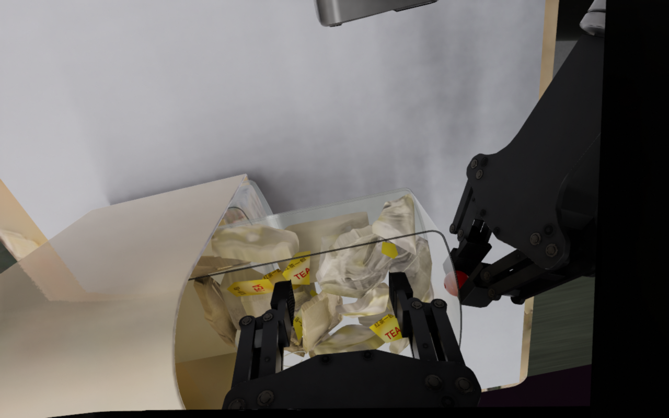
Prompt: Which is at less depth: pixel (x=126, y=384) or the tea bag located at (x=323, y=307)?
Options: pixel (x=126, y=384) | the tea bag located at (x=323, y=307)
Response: pixel (x=126, y=384)

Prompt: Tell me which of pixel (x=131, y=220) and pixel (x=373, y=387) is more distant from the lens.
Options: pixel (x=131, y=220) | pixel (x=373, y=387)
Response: pixel (x=131, y=220)

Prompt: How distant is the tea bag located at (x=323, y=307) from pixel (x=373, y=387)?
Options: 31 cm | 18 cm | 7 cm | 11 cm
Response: 11 cm

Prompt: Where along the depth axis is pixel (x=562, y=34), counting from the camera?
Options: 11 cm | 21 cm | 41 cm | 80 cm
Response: 41 cm

